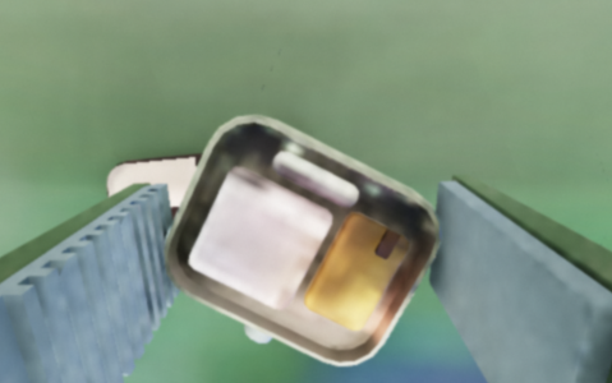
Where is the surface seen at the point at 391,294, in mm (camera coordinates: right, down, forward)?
(18, 22, 82)

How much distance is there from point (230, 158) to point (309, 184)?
1.7 cm

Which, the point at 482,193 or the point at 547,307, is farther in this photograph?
the point at 482,193

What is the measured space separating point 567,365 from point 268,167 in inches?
2.24

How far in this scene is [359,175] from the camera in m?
0.08

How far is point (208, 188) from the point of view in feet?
0.26

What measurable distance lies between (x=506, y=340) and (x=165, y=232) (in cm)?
6.2

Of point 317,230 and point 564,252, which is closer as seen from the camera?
point 564,252

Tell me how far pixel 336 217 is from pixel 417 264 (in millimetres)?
19

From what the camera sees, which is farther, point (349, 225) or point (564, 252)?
point (349, 225)

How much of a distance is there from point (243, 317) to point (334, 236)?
25 mm

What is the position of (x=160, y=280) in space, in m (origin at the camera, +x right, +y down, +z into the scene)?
(-0.028, 0.017, 0.074)

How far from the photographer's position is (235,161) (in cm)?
8.0

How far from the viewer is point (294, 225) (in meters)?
0.08

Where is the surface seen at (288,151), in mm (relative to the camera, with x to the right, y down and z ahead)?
(-4, -8, 79)

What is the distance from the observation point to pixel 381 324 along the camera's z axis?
82mm

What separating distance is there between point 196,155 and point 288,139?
0.07 metres

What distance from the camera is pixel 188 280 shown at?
3.20 inches

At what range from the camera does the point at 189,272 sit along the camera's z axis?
8.2 centimetres

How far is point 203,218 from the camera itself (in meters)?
0.08

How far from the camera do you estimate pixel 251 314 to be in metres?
0.08
